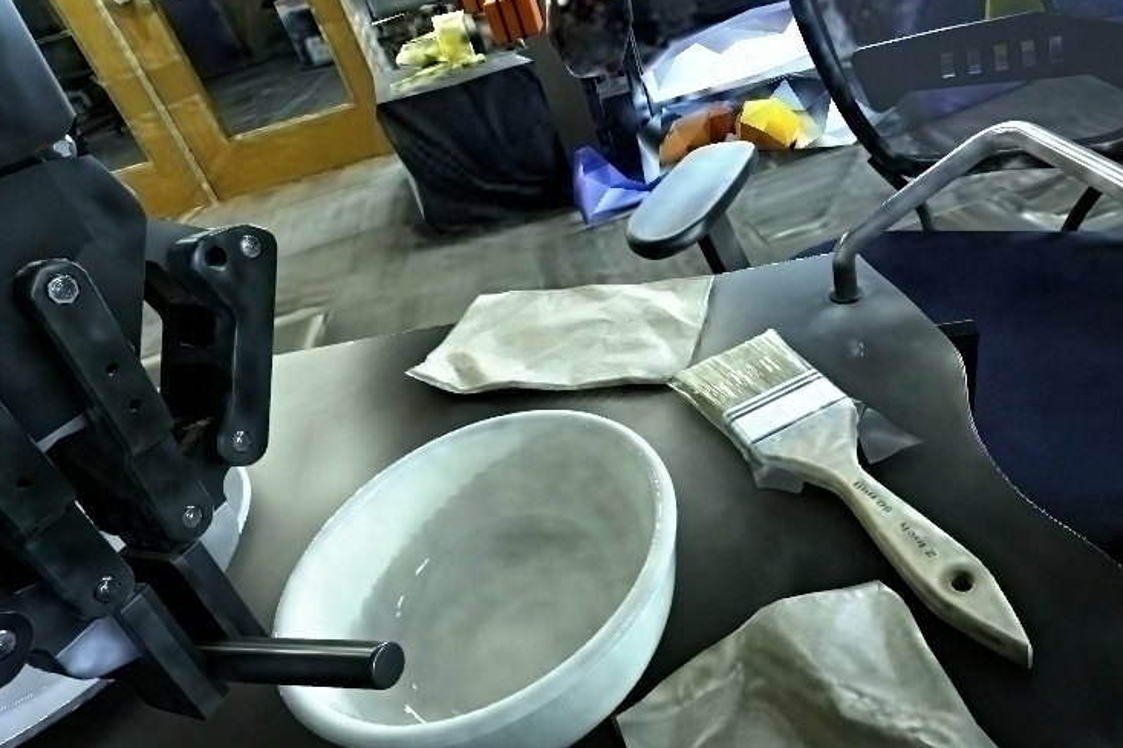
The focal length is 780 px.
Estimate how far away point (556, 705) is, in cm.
20.3
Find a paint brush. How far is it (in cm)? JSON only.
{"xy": [755, 377], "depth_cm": 37.3}
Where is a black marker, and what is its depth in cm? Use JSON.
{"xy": [351, 664], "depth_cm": 15.7}
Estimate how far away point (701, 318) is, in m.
0.448
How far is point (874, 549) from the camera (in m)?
0.289
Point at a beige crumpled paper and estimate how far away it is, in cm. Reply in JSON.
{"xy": [556, 352], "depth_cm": 45.3}
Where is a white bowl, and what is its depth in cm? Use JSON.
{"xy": [550, 575], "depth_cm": 30.4}
